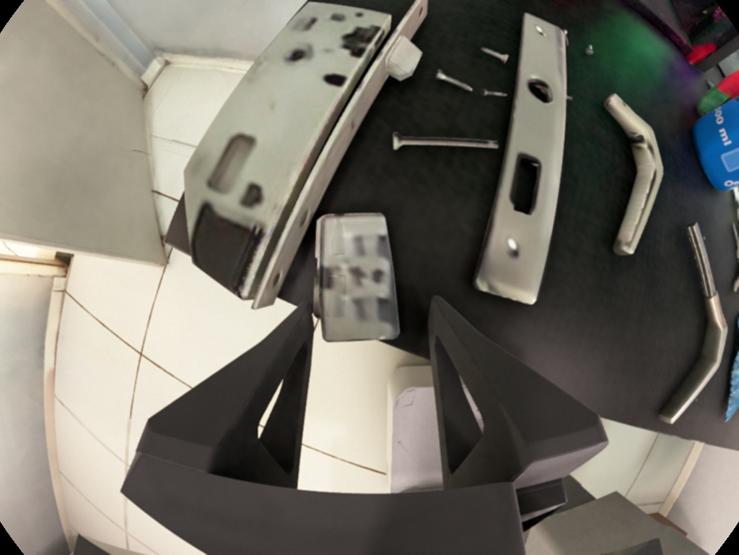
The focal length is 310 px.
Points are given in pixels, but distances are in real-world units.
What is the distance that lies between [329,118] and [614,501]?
1.825ft

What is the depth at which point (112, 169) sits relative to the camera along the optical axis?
2.110 ft

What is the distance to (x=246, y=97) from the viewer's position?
11.1 cm

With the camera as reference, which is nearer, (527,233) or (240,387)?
(240,387)

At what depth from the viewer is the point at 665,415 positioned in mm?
112

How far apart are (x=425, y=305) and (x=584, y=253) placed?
3.41 inches

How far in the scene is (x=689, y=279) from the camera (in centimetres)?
12.5

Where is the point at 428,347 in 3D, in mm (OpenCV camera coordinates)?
(24, 29, 122)

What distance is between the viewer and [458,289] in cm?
12.4

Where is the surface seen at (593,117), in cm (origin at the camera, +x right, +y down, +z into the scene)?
(13.3, -9.5, 12.9)

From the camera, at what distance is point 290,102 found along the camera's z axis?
0.364 feet

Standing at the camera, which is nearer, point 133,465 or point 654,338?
point 133,465

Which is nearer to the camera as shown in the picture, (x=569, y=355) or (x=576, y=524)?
(x=569, y=355)

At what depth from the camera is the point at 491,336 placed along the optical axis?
123mm

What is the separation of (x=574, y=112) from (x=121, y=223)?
981 millimetres

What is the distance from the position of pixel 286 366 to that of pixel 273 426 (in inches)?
1.10

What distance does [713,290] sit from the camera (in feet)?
0.366
